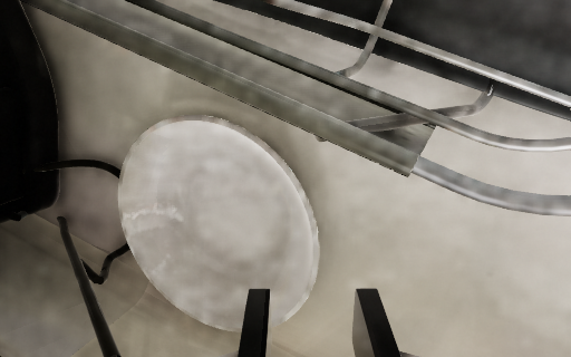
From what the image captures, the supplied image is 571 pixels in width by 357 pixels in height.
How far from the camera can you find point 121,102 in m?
0.28

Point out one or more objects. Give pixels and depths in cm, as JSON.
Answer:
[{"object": "white dish", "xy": [232, 223], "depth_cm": 26.1}]

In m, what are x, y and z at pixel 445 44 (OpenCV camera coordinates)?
(0.063, -0.053, 0.156)

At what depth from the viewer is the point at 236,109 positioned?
9.44 inches

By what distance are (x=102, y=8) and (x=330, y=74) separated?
9.1cm

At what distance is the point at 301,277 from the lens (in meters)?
0.23

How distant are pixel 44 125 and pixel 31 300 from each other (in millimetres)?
131

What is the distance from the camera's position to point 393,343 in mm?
102

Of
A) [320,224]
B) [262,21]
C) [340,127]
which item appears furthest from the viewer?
[320,224]

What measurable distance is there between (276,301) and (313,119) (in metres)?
0.17

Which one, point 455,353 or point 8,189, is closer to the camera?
point 455,353

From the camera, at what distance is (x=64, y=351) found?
267mm

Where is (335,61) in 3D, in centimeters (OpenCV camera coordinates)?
(2.6, -6.1, 20.7)

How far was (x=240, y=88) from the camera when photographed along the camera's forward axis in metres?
0.10

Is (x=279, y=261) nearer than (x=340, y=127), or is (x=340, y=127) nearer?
(x=340, y=127)

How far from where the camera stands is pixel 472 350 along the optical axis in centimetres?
22.6

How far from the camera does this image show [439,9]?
15.9 centimetres

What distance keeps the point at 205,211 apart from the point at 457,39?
0.595 feet
